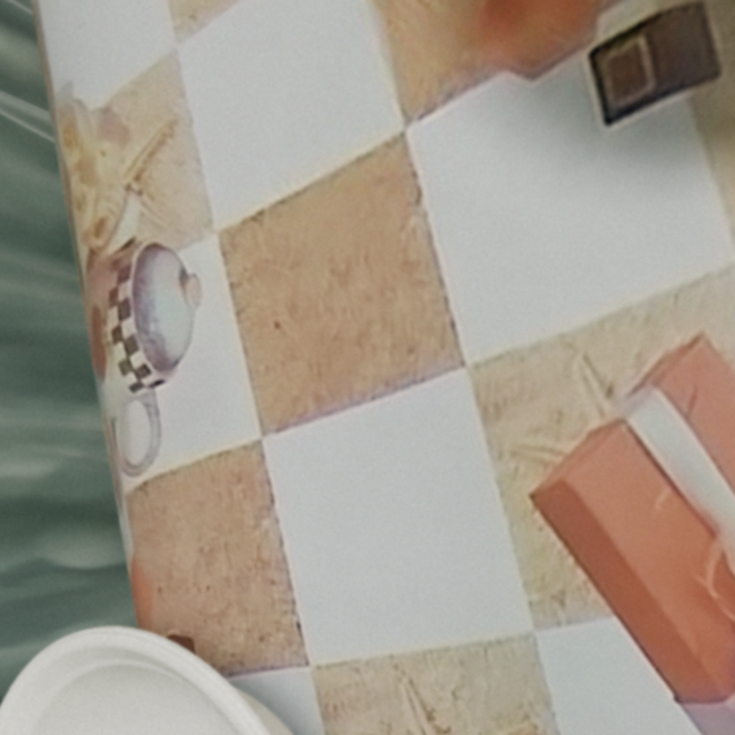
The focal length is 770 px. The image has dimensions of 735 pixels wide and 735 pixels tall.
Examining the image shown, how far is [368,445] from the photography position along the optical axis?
21.2 cm

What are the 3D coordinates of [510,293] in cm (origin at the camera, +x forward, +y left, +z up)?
(19.6, -3.5, 1.6)

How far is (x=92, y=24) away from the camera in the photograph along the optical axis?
301 millimetres

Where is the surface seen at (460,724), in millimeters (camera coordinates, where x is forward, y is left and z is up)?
(186, -23, -91)

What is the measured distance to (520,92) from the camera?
0.203 metres

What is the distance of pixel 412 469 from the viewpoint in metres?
0.203

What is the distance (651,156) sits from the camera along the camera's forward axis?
0.183 metres

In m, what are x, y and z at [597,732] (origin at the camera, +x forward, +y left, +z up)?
(0.168, -0.053, -0.084)

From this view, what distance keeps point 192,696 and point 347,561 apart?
0.071 metres

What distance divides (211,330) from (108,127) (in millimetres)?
94

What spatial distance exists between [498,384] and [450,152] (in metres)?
0.062

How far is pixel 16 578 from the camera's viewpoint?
67.8 cm

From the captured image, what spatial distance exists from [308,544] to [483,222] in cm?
10.0

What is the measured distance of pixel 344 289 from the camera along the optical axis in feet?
0.732

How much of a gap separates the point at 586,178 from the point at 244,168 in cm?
10.9

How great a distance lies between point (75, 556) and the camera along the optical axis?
0.741 metres

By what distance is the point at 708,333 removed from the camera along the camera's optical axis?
17.0cm
